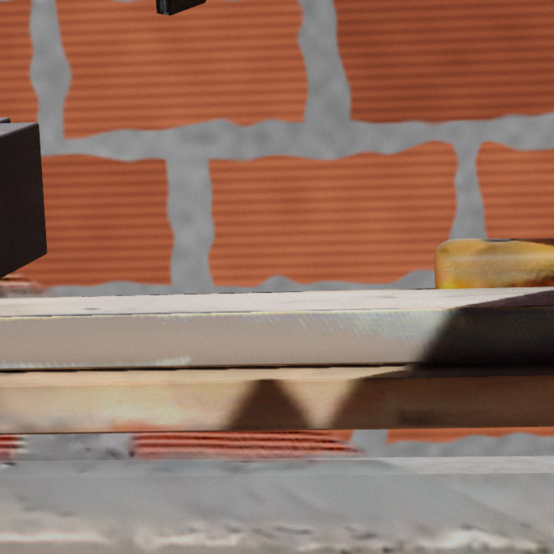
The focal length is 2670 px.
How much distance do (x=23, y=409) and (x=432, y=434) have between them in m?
1.795

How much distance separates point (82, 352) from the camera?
1047 mm

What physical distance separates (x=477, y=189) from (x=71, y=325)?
68.33 inches

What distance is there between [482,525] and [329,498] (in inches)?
6.28

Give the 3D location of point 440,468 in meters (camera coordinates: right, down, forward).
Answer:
(0.168, 0.197, 2.749)

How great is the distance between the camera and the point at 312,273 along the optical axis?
2.800 metres

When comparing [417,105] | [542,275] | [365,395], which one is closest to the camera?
[365,395]

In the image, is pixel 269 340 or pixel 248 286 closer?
pixel 269 340

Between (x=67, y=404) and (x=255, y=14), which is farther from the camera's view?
(x=255, y=14)

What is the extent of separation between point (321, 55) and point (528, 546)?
548 mm

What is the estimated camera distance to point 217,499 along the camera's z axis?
2.773 m

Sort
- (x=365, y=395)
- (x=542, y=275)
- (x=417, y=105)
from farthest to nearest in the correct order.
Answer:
(x=417, y=105) > (x=542, y=275) > (x=365, y=395)

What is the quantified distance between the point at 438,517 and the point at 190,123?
485mm

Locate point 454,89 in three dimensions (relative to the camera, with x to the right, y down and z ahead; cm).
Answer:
(18.2, -19.2, 274.3)

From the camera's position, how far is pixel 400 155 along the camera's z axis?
2764 mm

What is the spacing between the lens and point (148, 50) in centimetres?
279.6

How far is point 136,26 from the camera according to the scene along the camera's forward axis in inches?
110.03

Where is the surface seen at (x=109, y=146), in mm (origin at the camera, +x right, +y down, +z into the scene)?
(-177, -137, 2820)

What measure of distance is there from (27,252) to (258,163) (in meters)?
1.445

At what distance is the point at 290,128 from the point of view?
2.781m

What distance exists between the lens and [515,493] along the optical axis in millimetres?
2713

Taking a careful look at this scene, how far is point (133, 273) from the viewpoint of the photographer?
111.64 inches
